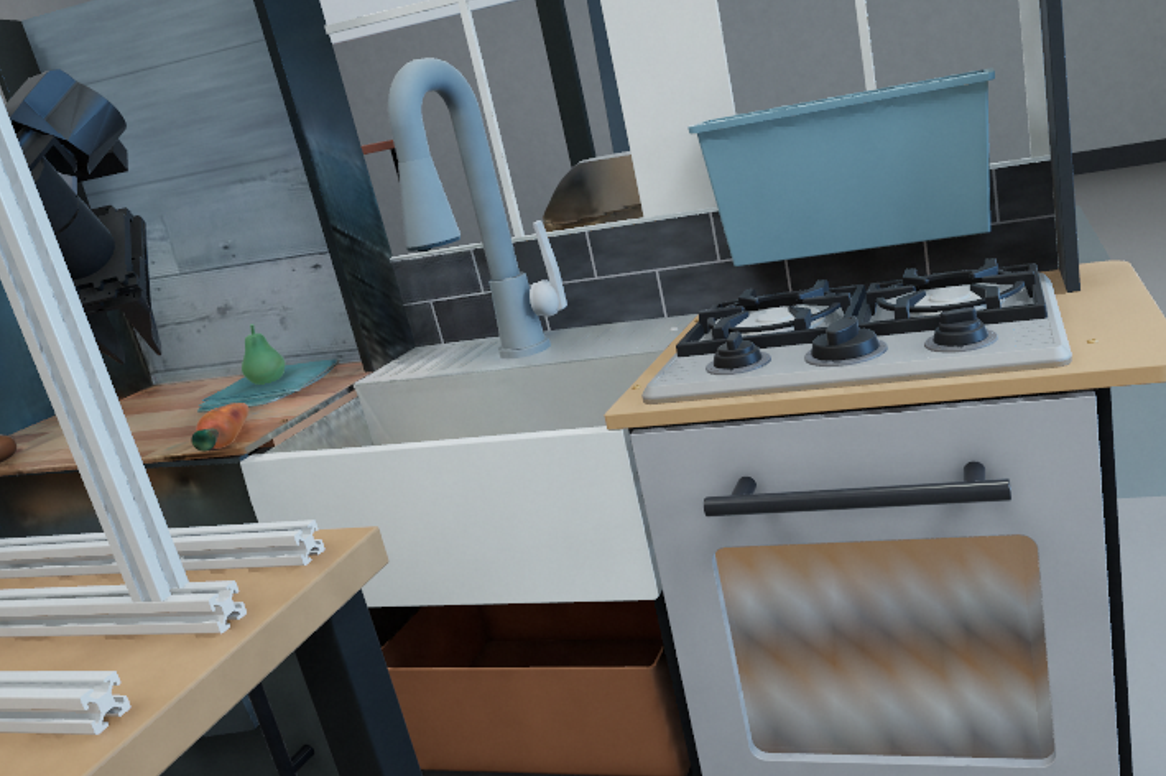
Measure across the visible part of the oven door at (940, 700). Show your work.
True span ≈ 31.5 cm
Endpoints: (689, 716), (1114, 689)
Apparent span = sqrt((1114 - 689)^2 + (716 - 689)^2) = 426 px
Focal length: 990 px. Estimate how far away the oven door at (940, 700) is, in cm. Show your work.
Depth = focal length * true span / apparent span = 990 * 31.5 / 426 = 73.2 cm
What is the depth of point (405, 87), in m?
0.80
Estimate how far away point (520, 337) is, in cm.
92.9
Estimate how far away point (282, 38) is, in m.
0.90
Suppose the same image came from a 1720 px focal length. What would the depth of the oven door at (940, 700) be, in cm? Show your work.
Depth = focal length * true span / apparent span = 1720 * 31.5 / 426 = 127.2 cm
